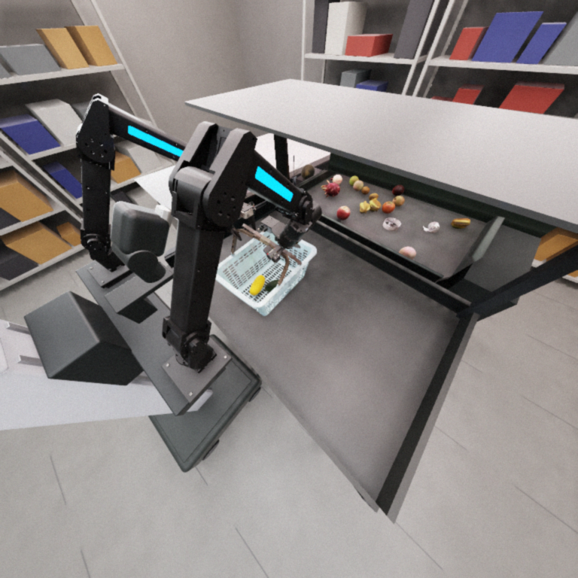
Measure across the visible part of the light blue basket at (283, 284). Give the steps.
Real span: about 34.1 cm
Edge pixels: (231, 249), (295, 284)
Span in pixels = sqrt((295 - 231)^2 + (284 - 249)^2) = 73 px
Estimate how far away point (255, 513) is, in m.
1.02
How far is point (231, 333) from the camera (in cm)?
79.1
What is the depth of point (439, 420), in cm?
123.8
